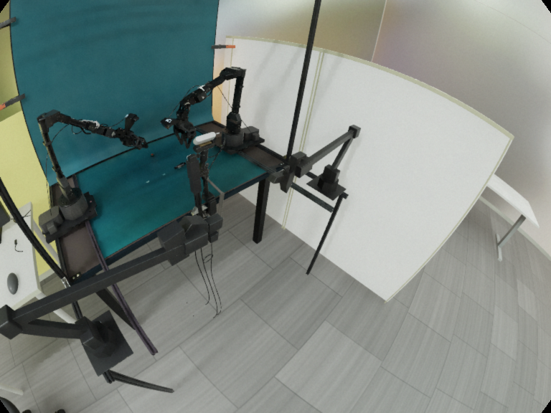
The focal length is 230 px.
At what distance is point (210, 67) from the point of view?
131.4cm

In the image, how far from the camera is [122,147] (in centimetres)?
114.2

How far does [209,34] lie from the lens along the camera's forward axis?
1.146 metres

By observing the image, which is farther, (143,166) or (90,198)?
(143,166)

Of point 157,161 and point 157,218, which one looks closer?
point 157,218

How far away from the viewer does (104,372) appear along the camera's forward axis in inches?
15.16

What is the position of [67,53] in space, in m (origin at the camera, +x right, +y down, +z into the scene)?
(-0.990, -0.728, 0.603)

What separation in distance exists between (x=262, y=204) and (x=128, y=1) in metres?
1.461

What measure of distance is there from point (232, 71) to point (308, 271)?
1.341 meters

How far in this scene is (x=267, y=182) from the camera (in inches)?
54.51

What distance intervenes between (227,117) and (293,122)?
15.63 inches

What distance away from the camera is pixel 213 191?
102.2 cm

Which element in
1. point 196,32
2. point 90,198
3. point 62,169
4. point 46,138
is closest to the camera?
point 46,138

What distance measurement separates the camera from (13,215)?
320 mm

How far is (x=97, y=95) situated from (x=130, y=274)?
41.44 inches

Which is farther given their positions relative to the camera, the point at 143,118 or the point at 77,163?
the point at 143,118

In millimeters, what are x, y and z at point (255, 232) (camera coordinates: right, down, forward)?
(-150, 192, 1690)

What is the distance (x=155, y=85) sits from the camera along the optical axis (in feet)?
3.644

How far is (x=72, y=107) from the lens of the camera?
0.787 metres

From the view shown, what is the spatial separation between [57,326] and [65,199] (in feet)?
2.049

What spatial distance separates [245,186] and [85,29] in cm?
117.9

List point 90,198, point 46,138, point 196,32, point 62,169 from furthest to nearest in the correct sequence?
point 196,32
point 62,169
point 90,198
point 46,138

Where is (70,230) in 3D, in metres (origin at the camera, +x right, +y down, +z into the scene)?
(-0.846, 0.099, 0.692)
